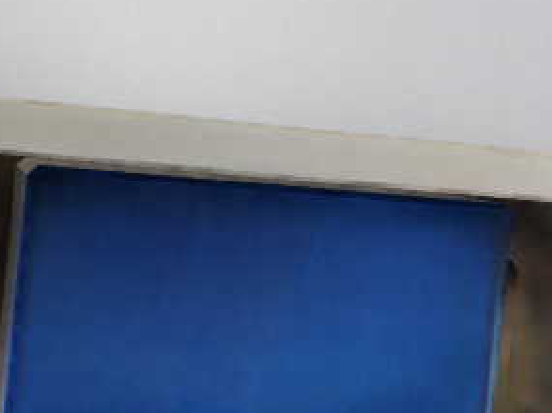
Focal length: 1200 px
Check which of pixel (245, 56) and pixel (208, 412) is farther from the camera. Pixel (245, 56).
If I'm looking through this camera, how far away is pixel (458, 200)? 14.3 cm.
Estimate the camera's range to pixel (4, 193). 15.5 cm.
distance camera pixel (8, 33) 15.8 cm.
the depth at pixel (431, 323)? 14.3 cm.
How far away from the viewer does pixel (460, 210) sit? 14.2 cm.
